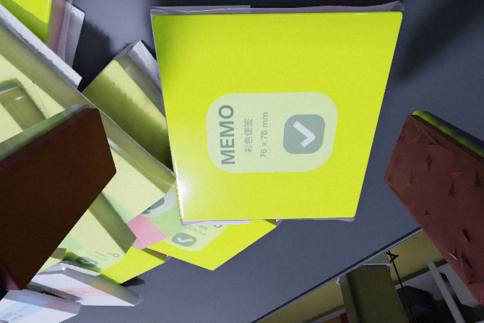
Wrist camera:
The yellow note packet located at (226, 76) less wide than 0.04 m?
no
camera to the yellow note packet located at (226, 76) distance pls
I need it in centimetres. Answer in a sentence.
The yellow note packet located at (226, 76) sits 8.7 cm from the camera.
